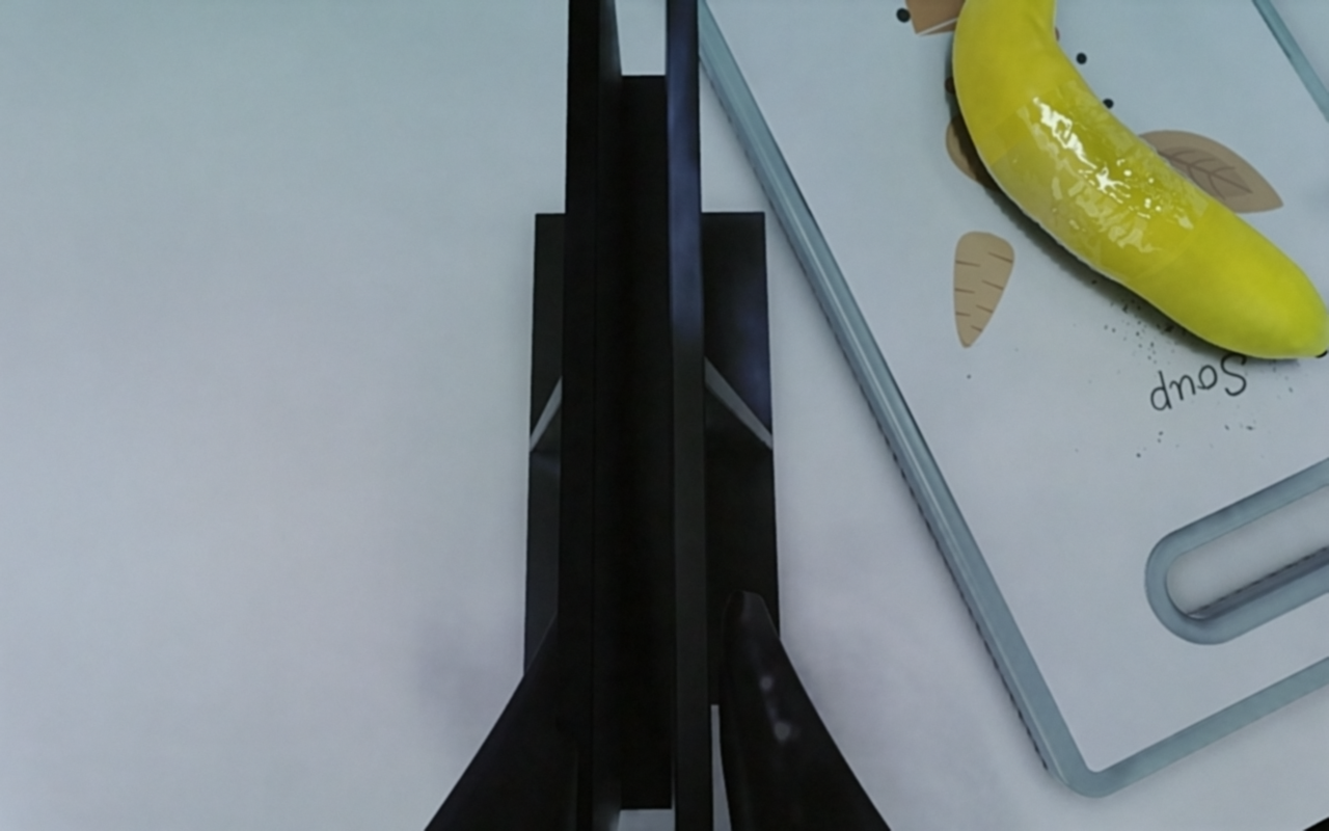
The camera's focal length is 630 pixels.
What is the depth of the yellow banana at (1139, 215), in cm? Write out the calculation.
Actual span ≈ 16.3 cm
Opposite edges: (958, 18), (1269, 358)
Span in the image = sqrt((1269 - 958)^2 + (358 - 18)^2) = 461 px
Depth = focal length * actual span / span in the image = 630 * 16.3 / 461 = 22.3 cm
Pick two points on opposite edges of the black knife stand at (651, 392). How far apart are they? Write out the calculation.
Actual span ≈ 15.8 cm
Opposite edges: (651, 74), (651, 809)
Span in the image = 809 - 74 = 735 px
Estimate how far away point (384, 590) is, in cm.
23.2
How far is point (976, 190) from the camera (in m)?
0.245
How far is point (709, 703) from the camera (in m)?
0.077
